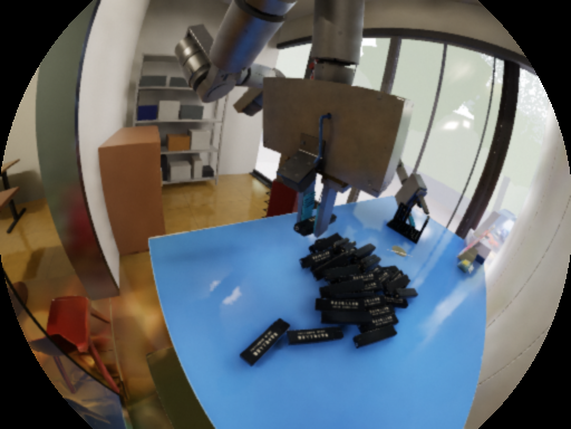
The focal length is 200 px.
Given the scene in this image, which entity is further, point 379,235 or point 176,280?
point 379,235

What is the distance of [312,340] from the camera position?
22.0 cm

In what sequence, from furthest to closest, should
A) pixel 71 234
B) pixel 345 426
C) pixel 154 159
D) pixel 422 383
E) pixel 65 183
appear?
1. pixel 154 159
2. pixel 71 234
3. pixel 65 183
4. pixel 422 383
5. pixel 345 426

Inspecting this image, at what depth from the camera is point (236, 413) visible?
5.01 inches

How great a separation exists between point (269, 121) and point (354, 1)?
15.0 cm

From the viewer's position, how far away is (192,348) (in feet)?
0.604

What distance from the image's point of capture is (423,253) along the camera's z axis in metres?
0.502

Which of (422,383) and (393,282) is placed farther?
(393,282)

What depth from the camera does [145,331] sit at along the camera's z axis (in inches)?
32.58

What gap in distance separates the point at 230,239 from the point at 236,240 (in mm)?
14

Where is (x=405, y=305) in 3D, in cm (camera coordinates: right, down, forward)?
(22.2, 16.8, 29.4)

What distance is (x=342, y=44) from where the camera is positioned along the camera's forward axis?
0.110m

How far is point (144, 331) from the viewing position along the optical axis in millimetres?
824

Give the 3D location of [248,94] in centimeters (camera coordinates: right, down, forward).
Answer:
(-10.4, -33.3, 47.6)

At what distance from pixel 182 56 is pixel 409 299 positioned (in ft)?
1.977

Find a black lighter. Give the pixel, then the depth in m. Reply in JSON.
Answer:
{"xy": [307, 228], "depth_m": 0.238}

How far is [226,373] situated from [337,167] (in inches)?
9.81

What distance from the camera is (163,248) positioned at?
31.7 cm
